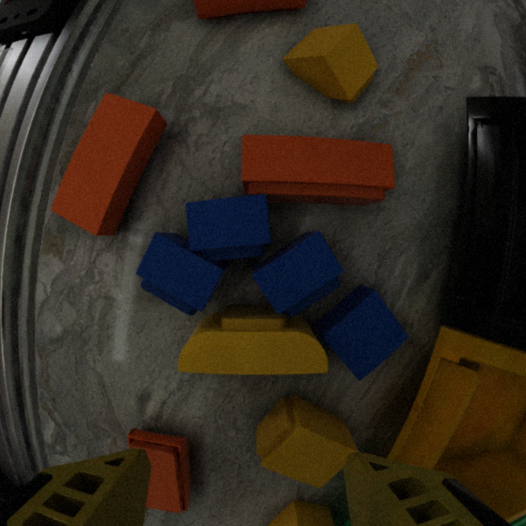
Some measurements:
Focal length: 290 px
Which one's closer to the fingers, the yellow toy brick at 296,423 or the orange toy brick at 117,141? Out of the yellow toy brick at 296,423 and the orange toy brick at 117,141, the TCP is closer to the yellow toy brick.
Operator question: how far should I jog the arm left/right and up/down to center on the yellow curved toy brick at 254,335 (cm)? The lateral and vertical move bringing the gripper in line with the yellow curved toy brick at 254,335 is 0.3 cm to the right and 3.2 cm up.
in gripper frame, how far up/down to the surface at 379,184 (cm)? The up/down move of the end effector in its own frame that lines it up with the surface at 379,184 is 9.1 cm up.
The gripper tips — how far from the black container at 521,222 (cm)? The black container at 521,222 is located 21.6 cm from the end effector's fingertips.
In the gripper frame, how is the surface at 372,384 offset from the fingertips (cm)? Measured from the fingertips in the end effector's frame, the surface at 372,384 lies 7.2 cm to the right, 1.9 cm down and 6.1 cm forward.
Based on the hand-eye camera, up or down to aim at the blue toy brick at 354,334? Going by the hand-eye camera, the hand must shift toward the blue toy brick at 354,334 up.
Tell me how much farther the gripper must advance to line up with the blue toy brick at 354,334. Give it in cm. Ignoring sideways offset, the blue toy brick at 354,334 is ahead of the fingertips along the gripper's axis by 4.6 cm.
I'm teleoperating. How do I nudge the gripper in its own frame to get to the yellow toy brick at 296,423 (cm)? Using the gripper's own axes, the move from the fingertips to the yellow toy brick at 296,423 is 2.3 cm to the right, 1.5 cm down and 3.3 cm forward.
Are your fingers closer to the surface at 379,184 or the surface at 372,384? Relative to the fingertips, the closer of the surface at 379,184 and the surface at 372,384 is the surface at 372,384.
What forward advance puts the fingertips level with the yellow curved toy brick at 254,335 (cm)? The forward distance from the fingertips along the approach axis to the yellow curved toy brick at 254,335 is 3.9 cm.
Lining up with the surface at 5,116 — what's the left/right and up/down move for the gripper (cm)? To point right at the surface at 5,116, I need to shift 17.7 cm to the left and 15.3 cm up.
